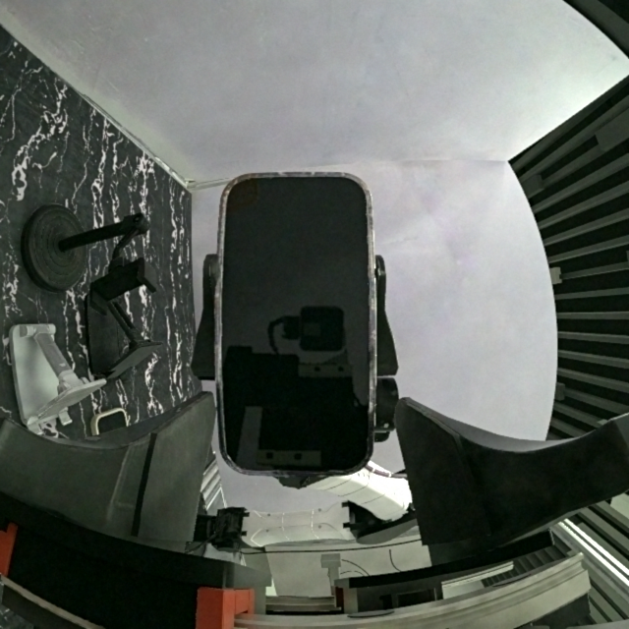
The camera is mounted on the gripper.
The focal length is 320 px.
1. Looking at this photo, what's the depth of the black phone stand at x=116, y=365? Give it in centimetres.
about 35.8 cm
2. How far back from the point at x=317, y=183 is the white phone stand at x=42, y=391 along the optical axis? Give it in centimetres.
about 10.9 cm
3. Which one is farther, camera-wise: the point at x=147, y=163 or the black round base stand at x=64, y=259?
the point at x=147, y=163
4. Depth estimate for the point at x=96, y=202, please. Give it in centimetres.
about 38.8 cm
